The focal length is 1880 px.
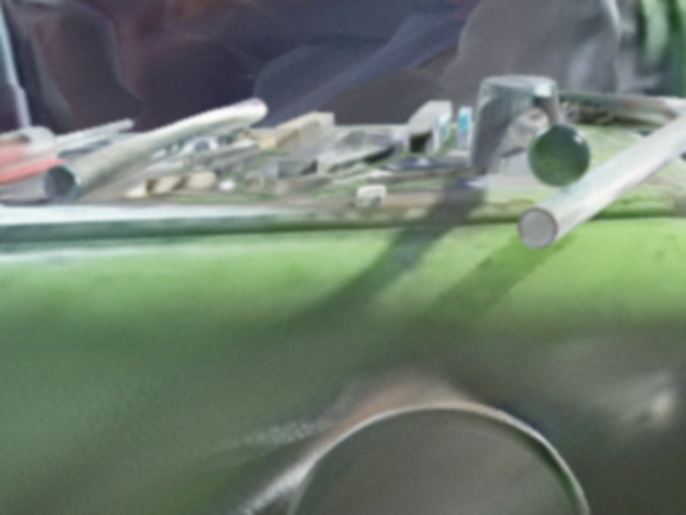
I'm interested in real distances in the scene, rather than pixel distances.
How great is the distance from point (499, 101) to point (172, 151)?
0.199m

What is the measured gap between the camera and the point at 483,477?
94.6cm

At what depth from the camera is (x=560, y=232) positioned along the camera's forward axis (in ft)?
2.938

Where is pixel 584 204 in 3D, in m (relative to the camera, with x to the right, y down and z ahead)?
(0.119, -0.026, 0.930)

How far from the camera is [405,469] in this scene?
3.082 ft

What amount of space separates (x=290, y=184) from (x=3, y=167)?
16.7 centimetres

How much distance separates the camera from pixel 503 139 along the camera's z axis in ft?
3.509

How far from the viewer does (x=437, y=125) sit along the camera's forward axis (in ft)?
3.781

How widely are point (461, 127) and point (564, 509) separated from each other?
0.290 meters

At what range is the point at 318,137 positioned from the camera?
1.174 m

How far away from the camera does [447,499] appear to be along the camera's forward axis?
3.104 feet

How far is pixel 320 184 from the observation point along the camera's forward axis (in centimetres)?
104.1

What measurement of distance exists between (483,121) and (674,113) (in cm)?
17.5

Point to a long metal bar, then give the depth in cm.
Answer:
(570,204), 91.5 cm

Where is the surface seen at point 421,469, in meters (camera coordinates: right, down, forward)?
(0.039, 0.106, 0.941)
